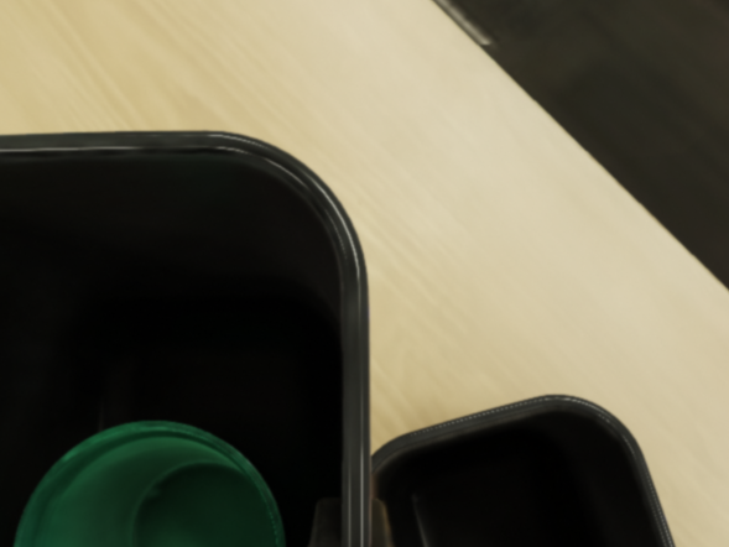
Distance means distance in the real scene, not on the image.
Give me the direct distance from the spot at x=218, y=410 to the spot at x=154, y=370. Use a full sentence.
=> The vector from the spot at x=218, y=410 to the spot at x=154, y=370 has a length of 30 mm.
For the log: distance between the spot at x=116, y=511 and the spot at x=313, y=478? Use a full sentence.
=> Going straight from the spot at x=116, y=511 to the spot at x=313, y=478 covers 72 mm.
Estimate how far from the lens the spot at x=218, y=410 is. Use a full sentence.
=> The camera is separated from the spot at x=218, y=410 by 339 mm.
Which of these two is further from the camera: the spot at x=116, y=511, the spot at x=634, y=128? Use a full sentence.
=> Comparing the spot at x=116, y=511 with the spot at x=634, y=128, the object at greater depth is the spot at x=634, y=128.
